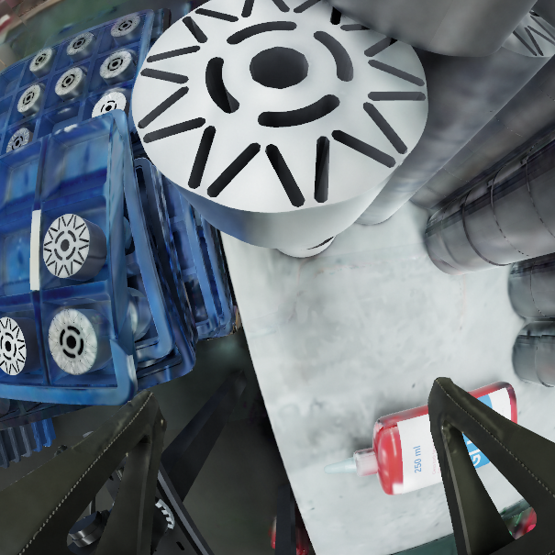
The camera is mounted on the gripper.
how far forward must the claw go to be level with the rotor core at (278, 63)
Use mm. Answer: 27 millimetres.
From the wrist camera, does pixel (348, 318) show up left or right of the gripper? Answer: Right.
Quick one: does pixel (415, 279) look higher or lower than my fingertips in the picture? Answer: Higher.
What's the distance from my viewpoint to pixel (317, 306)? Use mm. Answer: 306 millimetres.
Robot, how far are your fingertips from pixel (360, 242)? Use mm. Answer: 239 millimetres.
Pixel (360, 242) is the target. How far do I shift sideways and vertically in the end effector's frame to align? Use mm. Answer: 75 millimetres right, 42 millimetres down.
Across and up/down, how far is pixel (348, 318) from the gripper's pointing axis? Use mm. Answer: 59 millimetres right, 105 millimetres down.
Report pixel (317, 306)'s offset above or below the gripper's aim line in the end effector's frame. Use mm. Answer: 95 millimetres down.
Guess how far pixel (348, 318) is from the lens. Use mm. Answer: 304 millimetres.
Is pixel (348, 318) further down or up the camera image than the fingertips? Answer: Up.
